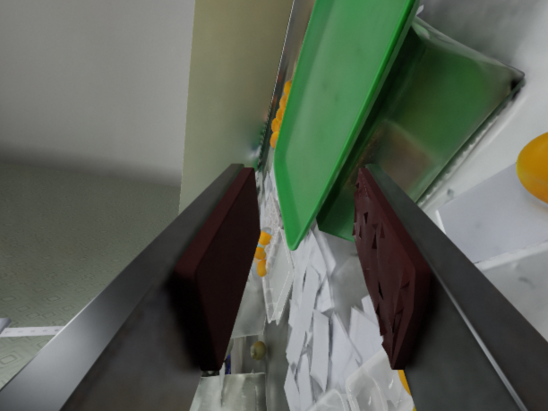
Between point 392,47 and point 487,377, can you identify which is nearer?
point 487,377

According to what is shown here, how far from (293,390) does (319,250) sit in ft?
1.007

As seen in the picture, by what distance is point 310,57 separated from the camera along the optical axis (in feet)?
1.176

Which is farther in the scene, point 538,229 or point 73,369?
point 538,229

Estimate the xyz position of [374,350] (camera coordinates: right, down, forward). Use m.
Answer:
(0.132, 0.182, 0.311)

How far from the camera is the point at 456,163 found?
23.2cm

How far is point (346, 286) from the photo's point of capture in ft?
1.304

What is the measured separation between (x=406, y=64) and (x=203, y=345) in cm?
23.9

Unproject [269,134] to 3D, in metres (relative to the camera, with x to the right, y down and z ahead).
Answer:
(0.011, -0.295, 1.141)

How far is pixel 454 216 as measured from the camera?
22.5 cm

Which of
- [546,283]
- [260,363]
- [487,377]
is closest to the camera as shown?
[487,377]

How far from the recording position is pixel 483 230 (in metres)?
0.196

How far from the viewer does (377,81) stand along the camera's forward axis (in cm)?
18.2

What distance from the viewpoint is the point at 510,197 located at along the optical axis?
179 millimetres

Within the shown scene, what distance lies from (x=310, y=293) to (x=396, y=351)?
495 mm

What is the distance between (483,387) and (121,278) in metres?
0.039

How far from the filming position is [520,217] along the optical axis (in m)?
0.170
